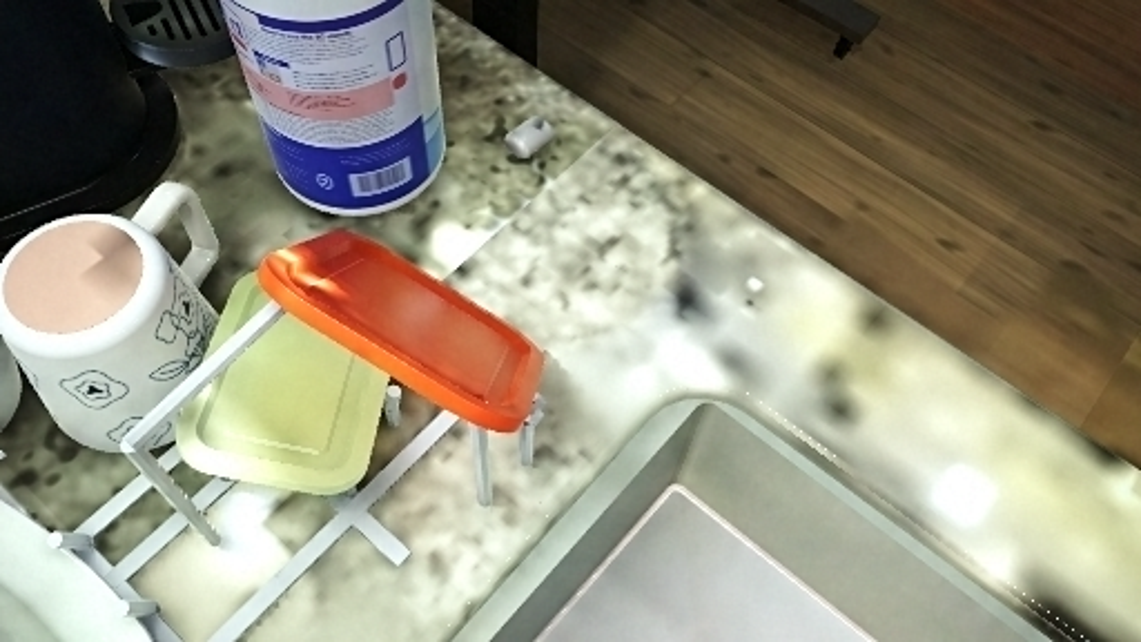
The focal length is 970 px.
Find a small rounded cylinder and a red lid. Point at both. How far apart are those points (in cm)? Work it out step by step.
Small rounded cylinder: pixel (529, 143), depth ≈ 61.1 cm
Red lid: pixel (498, 362), depth ≈ 48.0 cm
Offset in the image plane ≈ 13.3 cm
Depth offset = 61.1 - 48.0 = 13.1 cm
Straight-line distance = √(offset in the image plane² + depth offset²) = √(13.3² + 13.1²) = 18.7 cm
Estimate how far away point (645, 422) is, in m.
0.549
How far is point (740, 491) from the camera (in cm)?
61.7
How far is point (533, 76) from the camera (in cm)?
66.1
